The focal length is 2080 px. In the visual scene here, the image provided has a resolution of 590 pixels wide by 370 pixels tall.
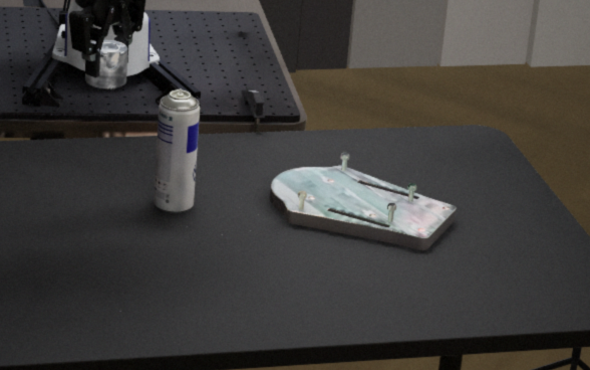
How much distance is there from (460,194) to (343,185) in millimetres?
192

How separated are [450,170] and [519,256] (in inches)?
11.63

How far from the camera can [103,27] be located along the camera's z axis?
9.444 ft

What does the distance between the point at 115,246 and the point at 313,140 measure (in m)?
0.509

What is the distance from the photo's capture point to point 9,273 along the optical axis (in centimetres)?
288.8

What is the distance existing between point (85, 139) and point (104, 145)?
1.43 inches

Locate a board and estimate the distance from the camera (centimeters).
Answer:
(316, 204), 311.0 centimeters

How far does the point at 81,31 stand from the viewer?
2851 mm

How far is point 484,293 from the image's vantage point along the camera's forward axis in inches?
116.07

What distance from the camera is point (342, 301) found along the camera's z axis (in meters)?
2.894

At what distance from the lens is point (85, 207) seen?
309.1 cm

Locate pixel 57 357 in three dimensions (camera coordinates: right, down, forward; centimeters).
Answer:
(-30.8, 22.4, 269.7)

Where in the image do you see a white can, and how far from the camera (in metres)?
[181,125], 3.035 metres

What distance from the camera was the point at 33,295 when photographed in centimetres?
284.0

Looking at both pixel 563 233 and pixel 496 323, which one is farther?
pixel 563 233

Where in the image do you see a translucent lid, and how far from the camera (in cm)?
(118, 64), 291.4 cm

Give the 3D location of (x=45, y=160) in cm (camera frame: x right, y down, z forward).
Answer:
(-38.8, -3.8, 322.6)

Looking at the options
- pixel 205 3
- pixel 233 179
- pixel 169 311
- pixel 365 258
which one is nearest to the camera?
pixel 169 311

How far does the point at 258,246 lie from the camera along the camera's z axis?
3021 mm

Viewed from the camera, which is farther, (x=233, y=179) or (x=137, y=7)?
(x=233, y=179)
